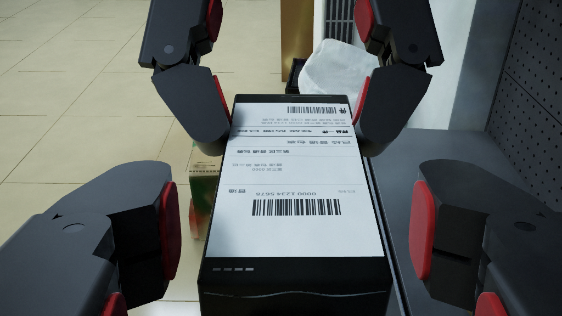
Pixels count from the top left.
Which one's further back, the point at (x=176, y=304) or the point at (x=545, y=284)?
A) the point at (x=176, y=304)
B) the point at (x=545, y=284)
A) the point at (x=176, y=304)
Which one's further back, the point at (x=541, y=109) or the point at (x=436, y=175)?
A) the point at (x=541, y=109)
B) the point at (x=436, y=175)
A) the point at (x=541, y=109)
Which one's further back, the point at (x=205, y=187) or the point at (x=174, y=69)?
A) the point at (x=205, y=187)
B) the point at (x=174, y=69)
A) the point at (x=205, y=187)
I want to know how far the point at (x=395, y=48) is from the camera.
A) 142 mm
B) 285 mm
C) 35 mm
D) 71 mm
B) 285 mm
